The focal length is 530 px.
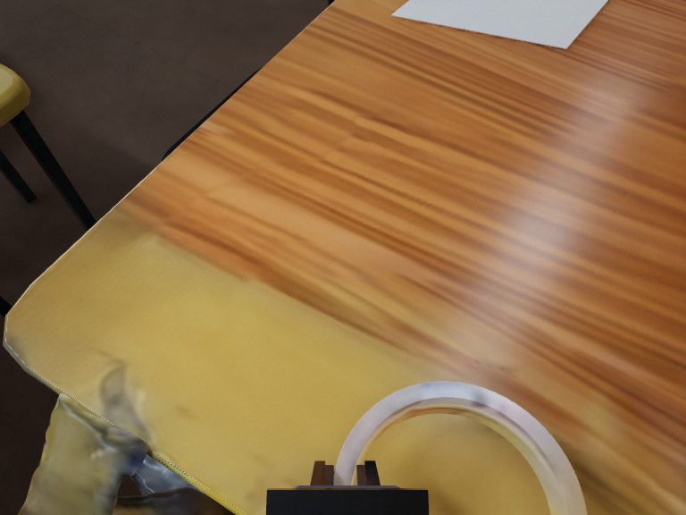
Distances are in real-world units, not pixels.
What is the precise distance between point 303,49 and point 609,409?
30.2cm

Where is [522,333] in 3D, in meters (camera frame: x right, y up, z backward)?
(0.091, -0.038, -0.268)

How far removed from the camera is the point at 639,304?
10.93 inches

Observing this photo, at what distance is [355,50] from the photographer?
38.5cm

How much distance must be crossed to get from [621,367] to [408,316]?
0.347 ft

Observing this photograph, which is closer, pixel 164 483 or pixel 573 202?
pixel 573 202

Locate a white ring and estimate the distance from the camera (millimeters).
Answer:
(511, 425), 198 millimeters

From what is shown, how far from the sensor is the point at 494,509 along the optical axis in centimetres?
22.5

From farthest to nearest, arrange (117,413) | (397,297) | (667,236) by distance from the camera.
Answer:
1. (667,236)
2. (397,297)
3. (117,413)

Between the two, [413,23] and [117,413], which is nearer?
[117,413]

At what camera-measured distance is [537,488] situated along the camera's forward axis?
23.0cm

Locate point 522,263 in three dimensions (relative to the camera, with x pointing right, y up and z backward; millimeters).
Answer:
(98, -3, -290)

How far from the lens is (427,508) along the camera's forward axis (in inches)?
3.46

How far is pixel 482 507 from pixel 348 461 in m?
0.08

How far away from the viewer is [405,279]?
0.28m

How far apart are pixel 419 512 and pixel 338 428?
0.522 feet

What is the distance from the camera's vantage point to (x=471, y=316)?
10.73 inches

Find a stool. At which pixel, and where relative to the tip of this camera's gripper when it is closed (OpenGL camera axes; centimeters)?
(12, 93), offset (-50.6, 33.1, -62.2)

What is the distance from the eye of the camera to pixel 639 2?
0.42 meters
